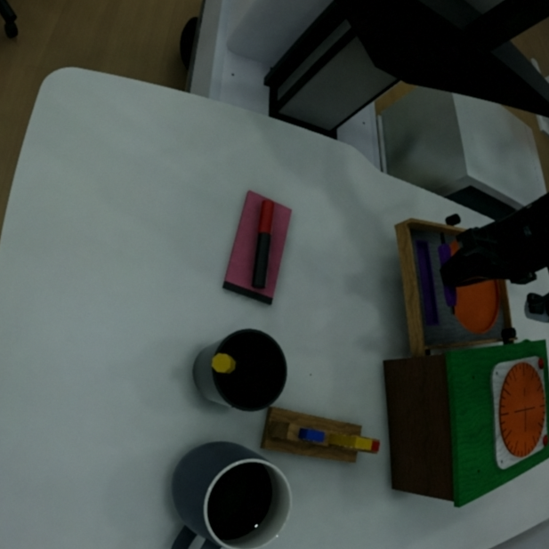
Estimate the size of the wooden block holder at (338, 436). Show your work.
Real size ≈ 12.0 cm
Opposite edges: (264, 426), (378, 449)
Apparent size = √((378 − 264)² + (449 − 426)²) = 116 px
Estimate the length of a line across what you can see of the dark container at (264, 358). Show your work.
Real size ≈ 6.9 cm
Opposite edges: (223, 337), (259, 410)
Apparent size = √((259 − 223)² + (410 − 337)²) = 81 px
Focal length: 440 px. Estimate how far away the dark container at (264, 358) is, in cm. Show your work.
Distance from the camera = focal length × real size ÷ apparent size = 440 × 6.9 ÷ 81 = 37.5 cm
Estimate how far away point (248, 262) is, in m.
0.455
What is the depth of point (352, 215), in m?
0.544
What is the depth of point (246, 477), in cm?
37.4
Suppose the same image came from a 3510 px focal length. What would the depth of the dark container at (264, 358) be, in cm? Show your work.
Distance from the camera = focal length × real size ÷ apparent size = 3510 × 6.9 ÷ 81 = 299.0 cm
